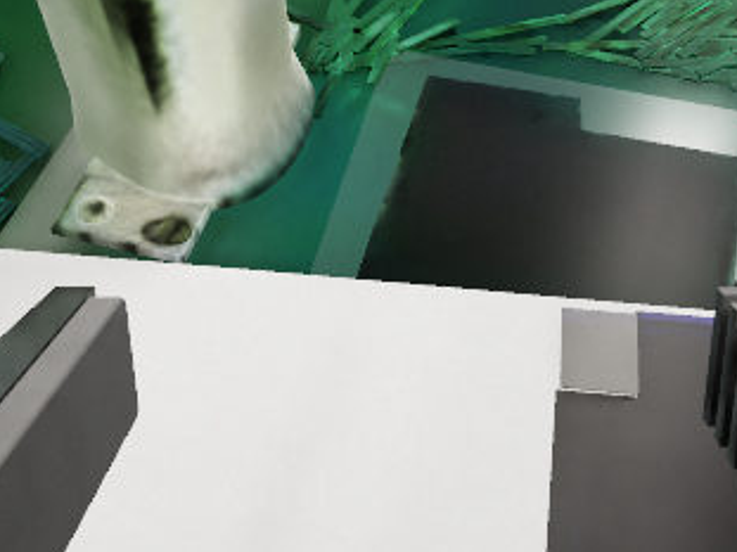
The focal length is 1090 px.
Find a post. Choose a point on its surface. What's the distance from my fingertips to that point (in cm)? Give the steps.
Where the fingertips would meet: at (420, 351), depth ≈ 9.7 cm
Post: at (190, 39), depth ≈ 26.4 cm
Forward = object depth - fingertip depth = 26.4 - 9.7 = 16.7 cm
Right of the fingertips ≈ -4.5 cm
Down from the fingertips ≈ -8.8 cm
Straight-line distance = √(forward² + right² + down²) = √(16.7² + (-4.5)² + (-8.8)²) = 19.4 cm
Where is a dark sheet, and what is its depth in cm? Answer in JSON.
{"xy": [529, 216], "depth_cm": 30.0}
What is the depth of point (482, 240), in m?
0.295
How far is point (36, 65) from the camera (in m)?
0.355
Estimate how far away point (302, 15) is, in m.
0.349
